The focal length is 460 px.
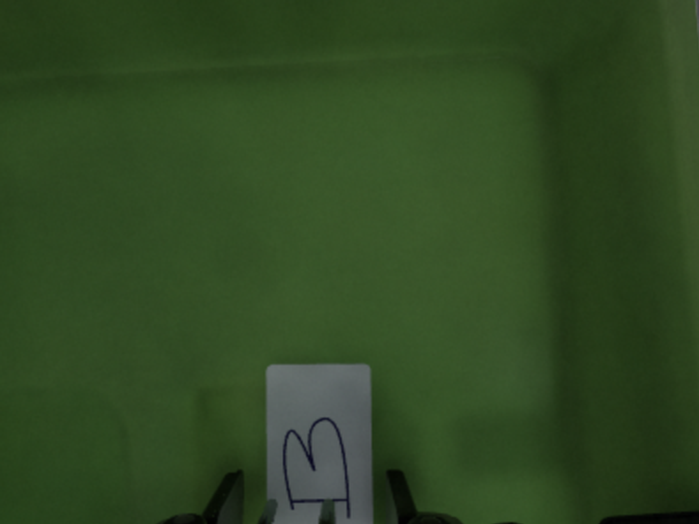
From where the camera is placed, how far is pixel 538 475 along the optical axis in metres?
0.165

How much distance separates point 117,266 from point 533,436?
0.162m

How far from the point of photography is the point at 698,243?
125 mm

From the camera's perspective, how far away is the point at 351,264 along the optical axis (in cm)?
16.6

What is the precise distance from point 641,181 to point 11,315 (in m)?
0.213

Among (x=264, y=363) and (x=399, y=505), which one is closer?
(x=399, y=505)

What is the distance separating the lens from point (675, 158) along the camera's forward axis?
12.8cm

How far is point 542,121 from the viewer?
6.72 inches

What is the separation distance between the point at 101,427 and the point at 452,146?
0.162m

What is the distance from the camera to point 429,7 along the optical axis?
0.495 feet

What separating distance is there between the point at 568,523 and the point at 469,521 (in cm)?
3.5

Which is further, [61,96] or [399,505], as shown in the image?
[61,96]

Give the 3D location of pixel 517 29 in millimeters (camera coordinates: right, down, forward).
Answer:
(58, -81, 162)

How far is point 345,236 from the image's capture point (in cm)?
16.7

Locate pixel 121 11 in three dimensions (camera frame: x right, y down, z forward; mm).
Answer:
(-72, -79, 142)

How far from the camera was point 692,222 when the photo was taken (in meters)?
0.126

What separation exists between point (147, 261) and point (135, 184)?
2.8cm

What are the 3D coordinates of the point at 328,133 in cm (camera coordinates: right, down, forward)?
(-0.8, -4.7, 16.8)

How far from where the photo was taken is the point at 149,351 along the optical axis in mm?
162
